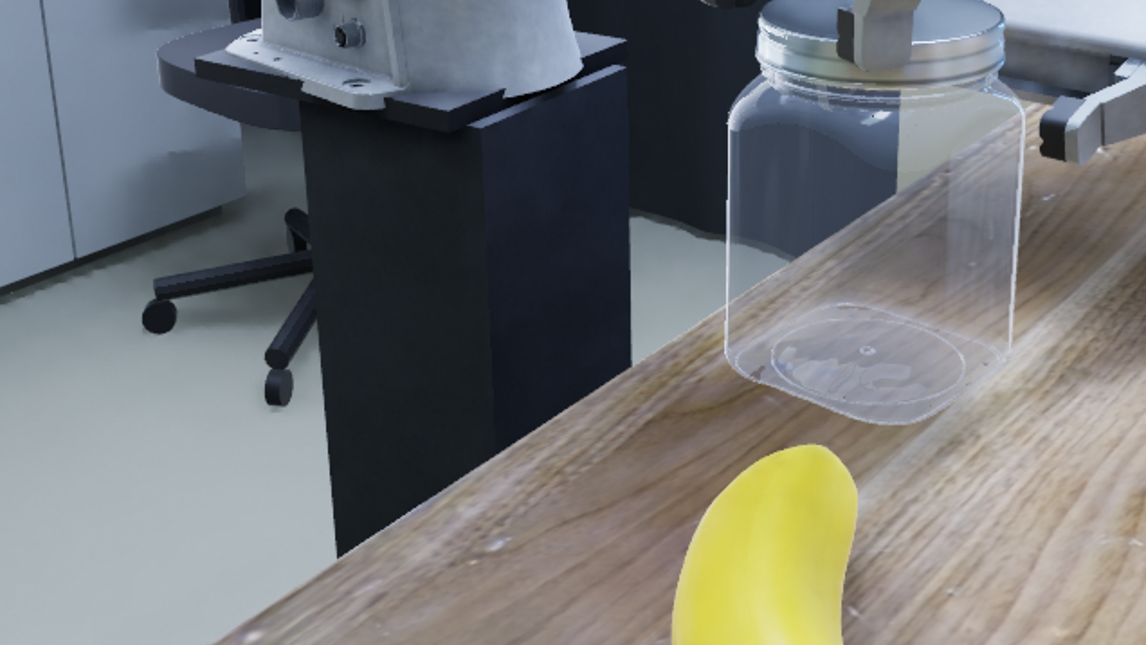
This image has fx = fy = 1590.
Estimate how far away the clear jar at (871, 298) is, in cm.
53.8
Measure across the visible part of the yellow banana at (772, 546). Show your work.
True span ≈ 4.5 cm
Opposite edges: (688, 546), (851, 546)
Span in pixels = 851 - 688 = 163 px
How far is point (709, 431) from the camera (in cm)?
53.2
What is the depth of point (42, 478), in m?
2.218
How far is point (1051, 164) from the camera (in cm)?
77.1
